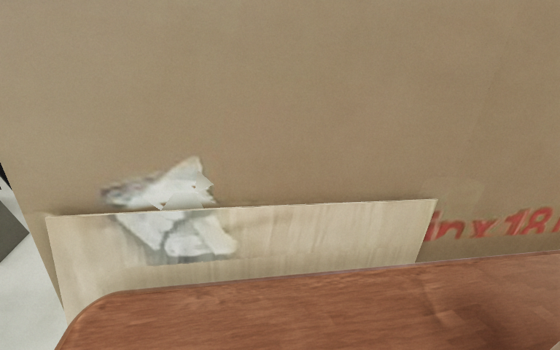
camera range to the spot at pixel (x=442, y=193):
13 centimetres
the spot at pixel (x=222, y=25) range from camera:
8 centimetres
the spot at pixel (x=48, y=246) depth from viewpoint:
10 centimetres
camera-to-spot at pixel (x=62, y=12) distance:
7 centimetres
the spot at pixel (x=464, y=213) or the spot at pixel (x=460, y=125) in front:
The spot at pixel (x=460, y=125)
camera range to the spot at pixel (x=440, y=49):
10 centimetres
